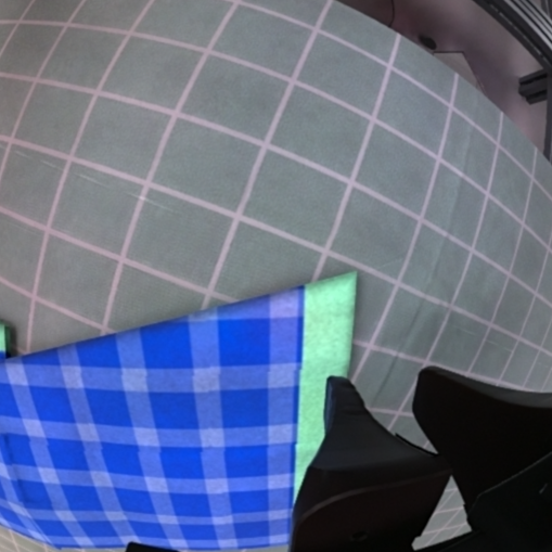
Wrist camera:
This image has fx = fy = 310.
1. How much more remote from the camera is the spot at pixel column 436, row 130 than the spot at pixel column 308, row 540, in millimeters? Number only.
115
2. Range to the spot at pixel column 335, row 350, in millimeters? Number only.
159
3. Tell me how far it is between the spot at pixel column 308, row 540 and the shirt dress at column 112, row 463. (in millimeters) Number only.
177
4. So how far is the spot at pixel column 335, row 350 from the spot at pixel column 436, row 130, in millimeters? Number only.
141
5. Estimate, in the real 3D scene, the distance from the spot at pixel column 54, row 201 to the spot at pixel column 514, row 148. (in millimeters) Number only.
297
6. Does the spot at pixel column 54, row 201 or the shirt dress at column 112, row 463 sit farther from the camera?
shirt dress at column 112, row 463
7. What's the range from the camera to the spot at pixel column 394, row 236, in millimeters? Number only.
158
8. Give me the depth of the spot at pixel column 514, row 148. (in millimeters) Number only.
162
